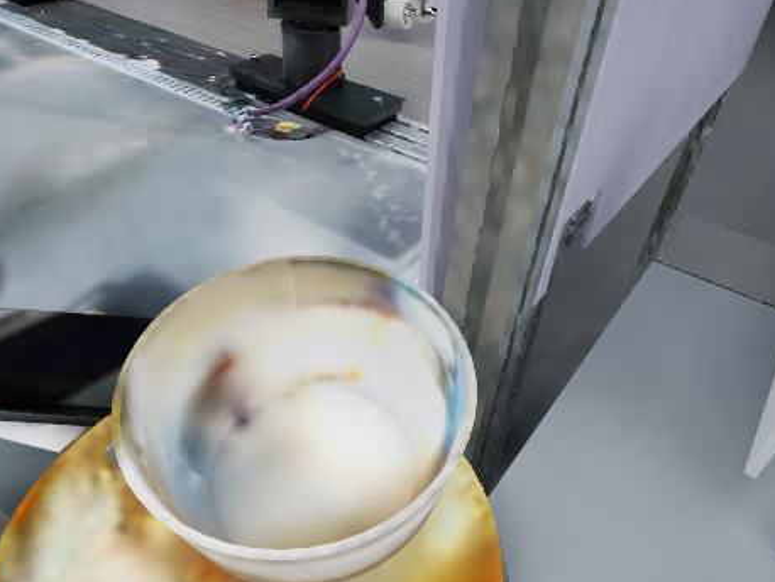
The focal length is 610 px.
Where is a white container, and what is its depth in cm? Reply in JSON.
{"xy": [352, 450], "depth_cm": 28.7}
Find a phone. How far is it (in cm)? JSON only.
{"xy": [85, 351], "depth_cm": 34.5}
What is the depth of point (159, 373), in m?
0.245
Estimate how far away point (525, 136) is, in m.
0.257
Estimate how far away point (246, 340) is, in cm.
28.4
